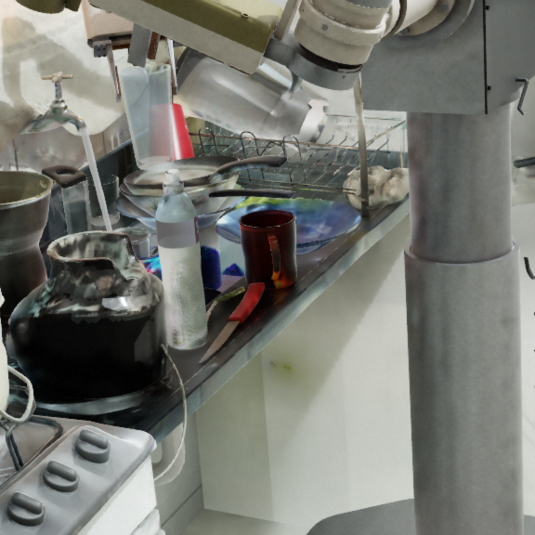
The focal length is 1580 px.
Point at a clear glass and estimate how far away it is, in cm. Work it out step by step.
Pixel: (146, 85)
Edges: (127, 118), (172, 116)
Size in pixels = √((172 − 127)² + (118 − 116)²) = 45 px
True size ≈ 6.6 cm
Depth = focal length × true size / size in pixels = 1580 × 6.6 / 45 = 231.7 cm
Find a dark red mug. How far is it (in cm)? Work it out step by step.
Pixel: (269, 256)
Edges: (242, 250), (296, 249)
Size in pixels = √((296 − 242)² + (250 − 249)²) = 54 px
True size ≈ 8.3 cm
Depth = focal length × true size / size in pixels = 1580 × 8.3 / 54 = 242.9 cm
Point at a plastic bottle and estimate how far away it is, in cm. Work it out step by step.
Pixel: (176, 273)
Edges: (171, 169), (188, 350)
Size in pixels = √((188 − 171)² + (350 − 169)²) = 182 px
True size ≈ 26.6 cm
Depth = focal length × true size / size in pixels = 1580 × 26.6 / 182 = 230.9 cm
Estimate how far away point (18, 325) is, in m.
2.179
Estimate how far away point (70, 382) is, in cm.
215.2
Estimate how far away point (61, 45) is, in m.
2.740
